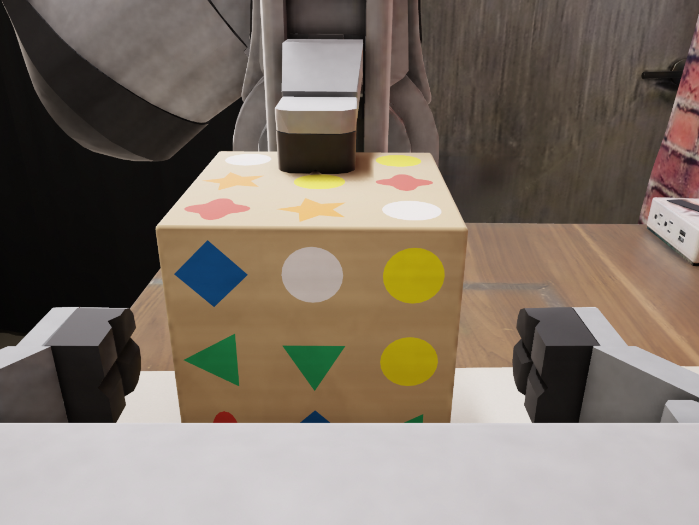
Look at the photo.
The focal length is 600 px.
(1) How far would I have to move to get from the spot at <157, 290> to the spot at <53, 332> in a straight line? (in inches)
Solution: 23.9
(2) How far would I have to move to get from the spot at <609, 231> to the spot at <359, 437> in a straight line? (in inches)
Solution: 34.6
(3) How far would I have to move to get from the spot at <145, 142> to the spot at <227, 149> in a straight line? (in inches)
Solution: 68.2
